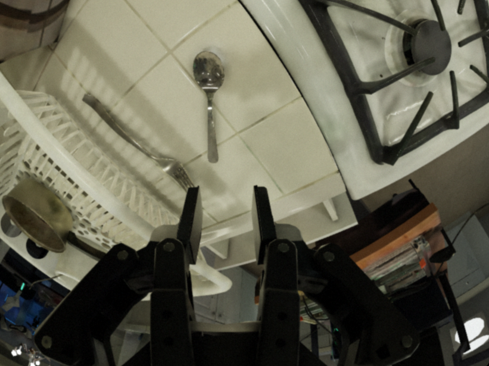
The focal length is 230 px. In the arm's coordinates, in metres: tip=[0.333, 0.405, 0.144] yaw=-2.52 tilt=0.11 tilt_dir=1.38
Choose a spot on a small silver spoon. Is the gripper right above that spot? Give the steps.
Small silver spoon: at (212, 77)
Going straight down, the gripper lands at: (237, 110)
Offset right in the picture ≈ -0.024 m
Offset up in the picture ≈ 0.035 m
Picture right, in the arm's axes = (cos(yaw), sin(yaw)) = (cos(-2.52), sin(-2.52)) = (-0.813, -0.582)
Picture up, in the arm's axes = (-sin(yaw), cos(yaw)) = (0.582, -0.813)
Move = offset right × picture right + offset up × picture up = -0.024 × (-0.813, -0.582) + 0.035 × (0.582, -0.813) = (0.040, -0.014) m
New position = tip + move = (0.333, 0.405) + (0.040, -0.014) = (0.373, 0.391) m
Length of the move = √(0.040² + (-0.014)²) = 0.042 m
Lined up (within 0.02 m)? 0.042 ≥ 0.02, so no
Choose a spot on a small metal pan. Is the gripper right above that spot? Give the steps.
Small metal pan: at (46, 217)
Going straight down, the gripper lands at: (237, 110)
Offset right in the picture ≈ -0.309 m
Offset up in the picture ≈ -0.149 m
Picture right, in the arm's axes = (cos(yaw), sin(yaw)) = (cos(-2.52), sin(-2.52)) = (-0.813, -0.582)
Picture up, in the arm's axes = (-sin(yaw), cos(yaw)) = (0.582, -0.813)
Move = offset right × picture right + offset up × picture up = -0.309 × (-0.813, -0.582) + (-0.149) × (0.582, -0.813) = (0.164, 0.301) m
New position = tip + move = (0.333, 0.405) + (0.164, 0.301) = (0.497, 0.706) m
Length of the move = √(0.164² + 0.301²) = 0.343 m
Lined up (within 0.02 m)? 0.343 ≥ 0.02, so no
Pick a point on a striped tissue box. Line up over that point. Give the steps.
Striped tissue box: at (31, 6)
Going straight down, the gripper lands at: (237, 110)
Offset right in the picture ≈ -0.180 m
Offset up in the picture ≈ 0.137 m
Picture right, in the arm's axes = (cos(yaw), sin(yaw)) = (cos(-2.52), sin(-2.52)) = (-0.813, -0.582)
Picture up, in the arm's axes = (-sin(yaw), cos(yaw)) = (0.582, -0.813)
Move = offset right × picture right + offset up × picture up = -0.180 × (-0.813, -0.582) + 0.137 × (0.582, -0.813) = (0.226, -0.007) m
New position = tip + move = (0.333, 0.405) + (0.226, -0.007) = (0.559, 0.398) m
Length of the move = √(0.226² + (-0.007)²) = 0.226 m
Lined up before the move (within 0.02 m)? 0.226 ≥ 0.02, so no
